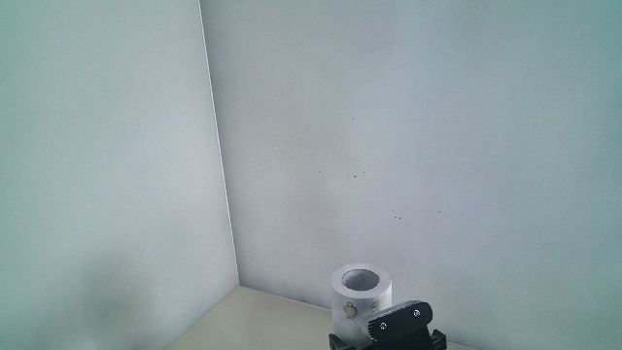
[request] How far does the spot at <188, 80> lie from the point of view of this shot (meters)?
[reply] 1.017m
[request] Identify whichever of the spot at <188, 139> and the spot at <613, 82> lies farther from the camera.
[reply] the spot at <188, 139>
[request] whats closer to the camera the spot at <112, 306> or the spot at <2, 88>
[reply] the spot at <2, 88>
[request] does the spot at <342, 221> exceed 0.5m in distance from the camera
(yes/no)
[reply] yes
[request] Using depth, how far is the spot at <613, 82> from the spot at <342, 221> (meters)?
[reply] 0.620m
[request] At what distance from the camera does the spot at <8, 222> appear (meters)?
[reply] 0.698m
